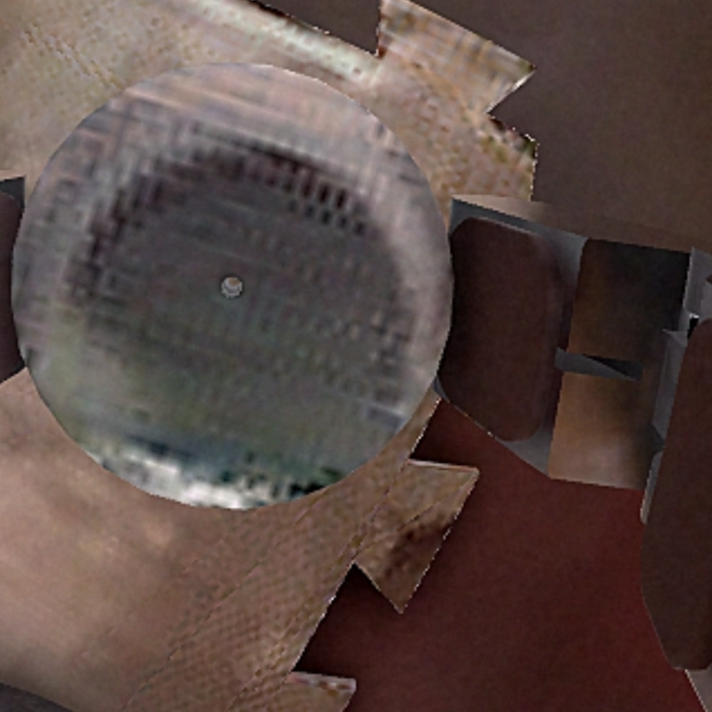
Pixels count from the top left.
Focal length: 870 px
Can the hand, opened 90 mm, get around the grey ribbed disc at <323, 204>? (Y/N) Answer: Y
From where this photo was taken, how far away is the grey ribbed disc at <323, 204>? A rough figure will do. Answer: The grey ribbed disc at <323, 204> is at a depth of 13 cm.
